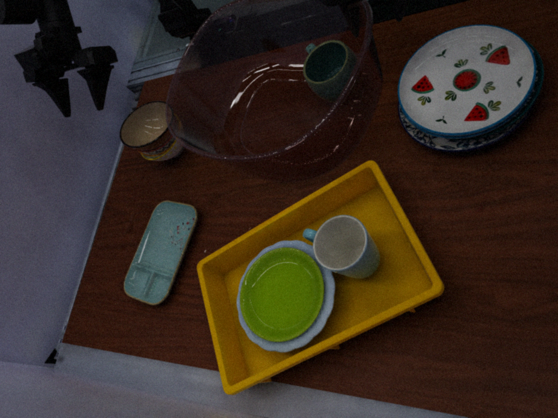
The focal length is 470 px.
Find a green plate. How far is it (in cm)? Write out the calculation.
Pixel: (291, 285)
Edge pixels: (281, 247), (281, 341)
Size in pixels = 341 - 247 = 94 px
Actual size ≈ 15.5 cm
Depth = focal length * actual size / size in pixels = 470 * 15.5 / 94 = 77.5 cm
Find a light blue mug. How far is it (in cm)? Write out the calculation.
Pixel: (347, 253)
Edge pixels: (327, 219), (360, 278)
Size in pixels = sqrt((360 - 327)^2 + (278 - 219)^2) = 68 px
Actual size ≈ 10.4 cm
Depth = focal length * actual size / size in pixels = 470 * 10.4 / 68 = 71.9 cm
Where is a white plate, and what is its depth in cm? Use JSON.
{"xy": [455, 75], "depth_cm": 76.8}
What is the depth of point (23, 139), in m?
1.073
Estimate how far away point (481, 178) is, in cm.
72.7
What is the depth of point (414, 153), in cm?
80.1
